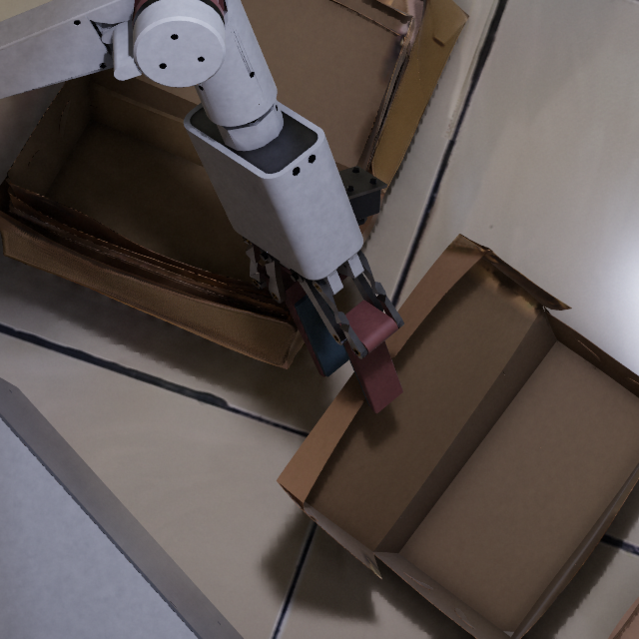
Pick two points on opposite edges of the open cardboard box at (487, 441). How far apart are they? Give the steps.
Actual size ≈ 17.9 cm
Endpoints: (394, 571), (570, 327)
Size in pixels = √((570 − 394)² + (571 − 327)²) = 301 px
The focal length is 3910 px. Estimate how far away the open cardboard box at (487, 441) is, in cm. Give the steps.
Depth = focal length × actual size / size in pixels = 3910 × 17.9 / 301 = 232.5 cm
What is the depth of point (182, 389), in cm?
237.5
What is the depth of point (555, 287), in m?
2.36
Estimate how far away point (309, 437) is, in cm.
223.3
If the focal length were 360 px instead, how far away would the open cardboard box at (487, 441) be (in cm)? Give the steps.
Depth = focal length × actual size / size in pixels = 360 × 17.9 / 301 = 21.4 cm
